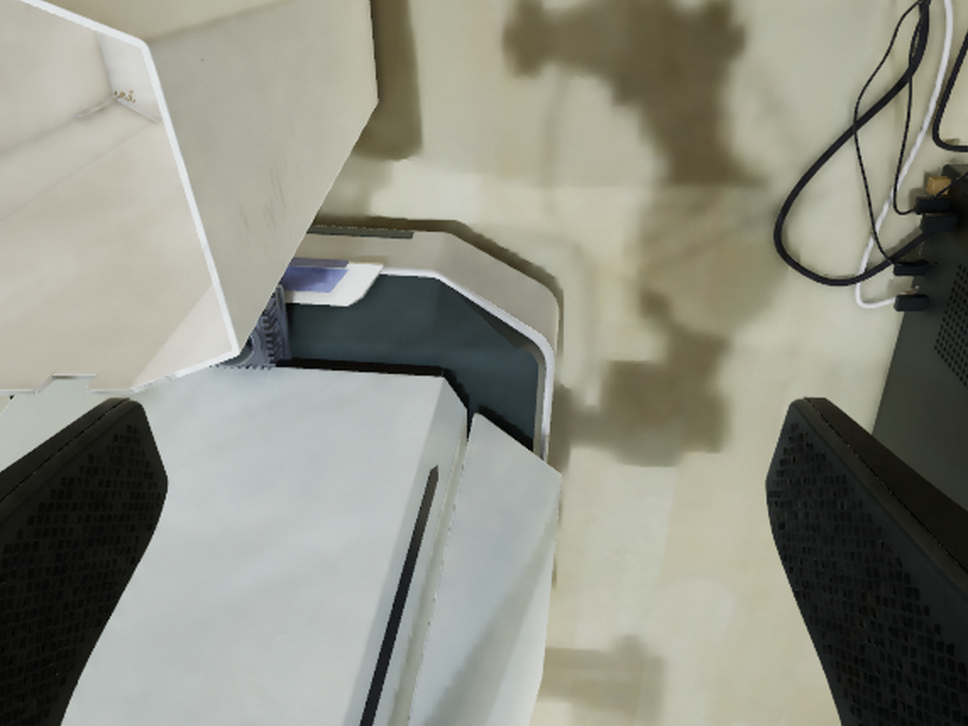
1. If we only count the gripper's forward direction, how far is the point at (x=459, y=611) from the fingertips?
(a) 15.4 inches
(b) 6.0 inches
(c) 9.6 inches
(d) 24.7 inches
c
2. What is the projected distance from the fingertips to the point at (x=285, y=14) along the approach direction?
(a) 14.6 inches
(b) 8.3 inches
a
3. How much reach is still needed along the approach axis to get level with the point at (x=261, y=258)?
(a) 9.8 inches
(b) 5.0 inches
a
